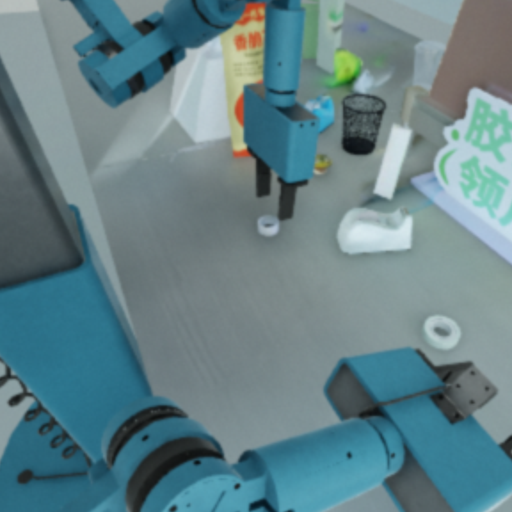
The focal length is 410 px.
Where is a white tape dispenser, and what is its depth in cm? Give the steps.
Pixel: (349, 235)
Endpoints: (337, 231), (412, 231)
Size in the image = 412 − 337 = 75 px
Actual size ≈ 11.9 cm
Distance from the camera = focal length × actual size ÷ size in the image = 410 × 11.9 ÷ 75 = 65.1 cm
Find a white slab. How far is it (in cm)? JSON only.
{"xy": [386, 189], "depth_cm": 76.9}
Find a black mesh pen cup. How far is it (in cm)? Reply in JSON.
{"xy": [368, 148], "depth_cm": 91.4}
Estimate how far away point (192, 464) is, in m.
0.214
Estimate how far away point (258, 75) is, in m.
0.781
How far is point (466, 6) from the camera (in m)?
0.654
